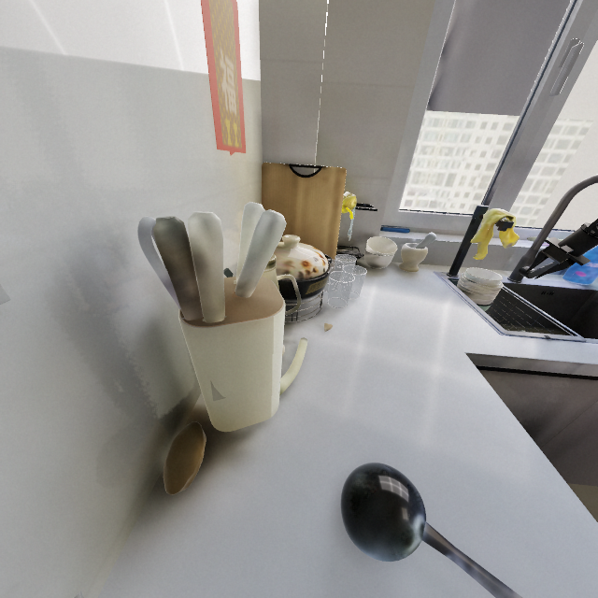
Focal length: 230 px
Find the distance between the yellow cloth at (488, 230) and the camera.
About 77.2 cm
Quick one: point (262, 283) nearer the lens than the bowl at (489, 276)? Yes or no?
Yes
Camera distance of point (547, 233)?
About 85.3 cm
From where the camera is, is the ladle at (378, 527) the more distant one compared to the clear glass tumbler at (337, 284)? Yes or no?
No
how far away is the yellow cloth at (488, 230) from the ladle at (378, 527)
About 91.1 cm
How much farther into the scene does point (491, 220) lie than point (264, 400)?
About 40.9 cm
